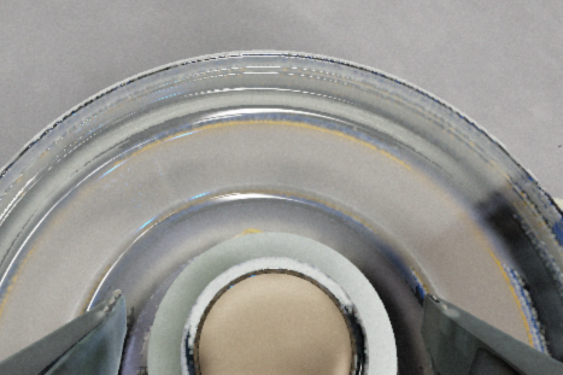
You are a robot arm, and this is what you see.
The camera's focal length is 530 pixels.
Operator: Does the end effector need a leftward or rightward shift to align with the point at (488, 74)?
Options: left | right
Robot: right
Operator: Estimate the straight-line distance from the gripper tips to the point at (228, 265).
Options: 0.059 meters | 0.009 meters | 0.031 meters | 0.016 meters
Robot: 0.031 meters
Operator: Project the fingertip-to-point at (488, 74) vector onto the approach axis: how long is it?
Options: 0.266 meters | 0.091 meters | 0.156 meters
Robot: 0.266 meters
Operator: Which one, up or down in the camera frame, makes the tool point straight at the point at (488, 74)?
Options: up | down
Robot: up
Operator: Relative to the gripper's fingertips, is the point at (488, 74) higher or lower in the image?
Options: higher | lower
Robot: higher
